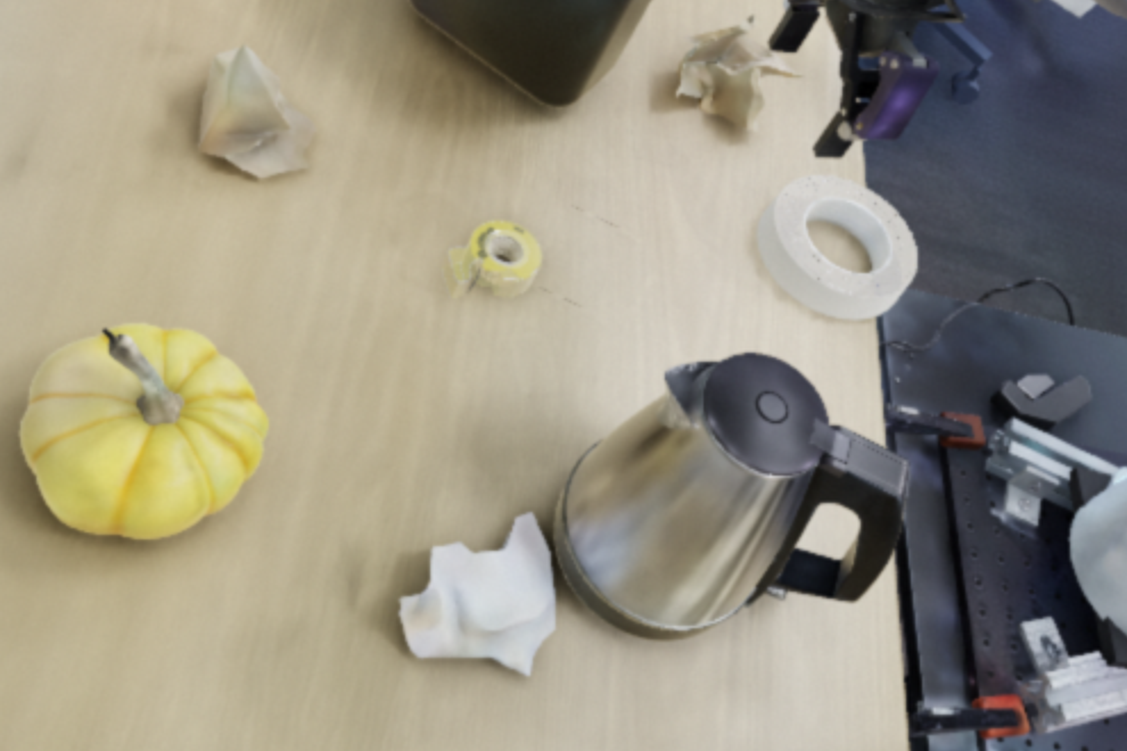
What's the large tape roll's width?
The physical width of the large tape roll comes out to 5.2 in.
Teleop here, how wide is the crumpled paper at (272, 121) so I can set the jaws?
Width-wise, the crumpled paper at (272, 121) comes in at 3.0 in.
